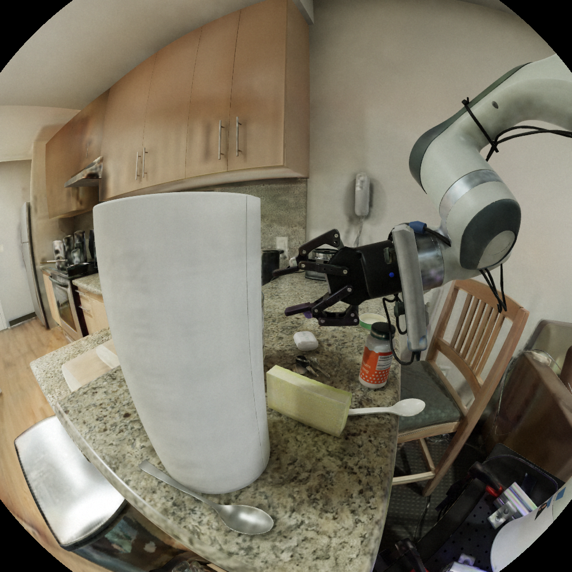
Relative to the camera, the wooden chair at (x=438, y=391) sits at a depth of 76 centimetres.
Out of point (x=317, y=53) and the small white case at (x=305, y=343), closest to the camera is the small white case at (x=305, y=343).
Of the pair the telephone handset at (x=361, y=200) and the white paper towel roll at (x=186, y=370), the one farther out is the telephone handset.
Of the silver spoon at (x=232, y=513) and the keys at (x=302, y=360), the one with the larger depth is the keys.
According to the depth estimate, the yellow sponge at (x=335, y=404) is 26 centimetres from the camera.
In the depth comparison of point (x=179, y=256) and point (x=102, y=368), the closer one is point (x=179, y=256).
